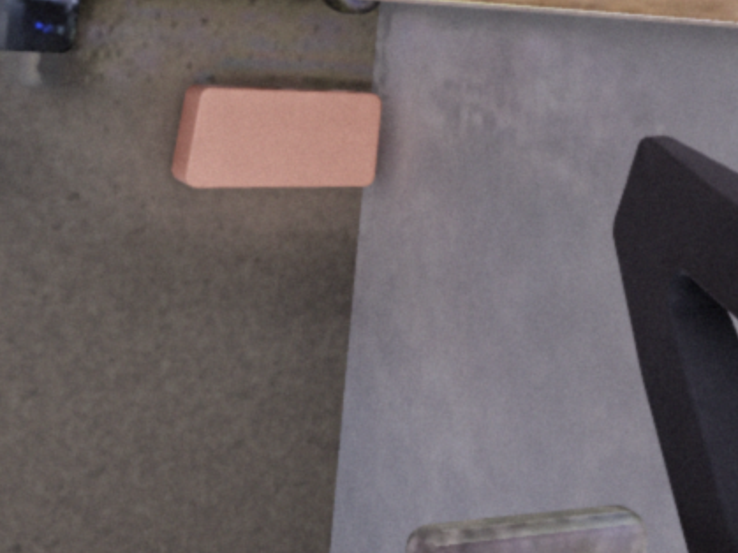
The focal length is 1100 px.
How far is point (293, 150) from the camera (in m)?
1.14
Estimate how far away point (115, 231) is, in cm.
115.9
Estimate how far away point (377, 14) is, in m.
1.21
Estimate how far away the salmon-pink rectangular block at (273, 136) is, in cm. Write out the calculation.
True size ≈ 21.4 cm
Endpoints: (177, 136), (378, 136)
Size in the image = 378 − 177 = 201 px
Depth = focal length × true size / size in the image = 1100 × 21.4 / 201 = 117.1 cm
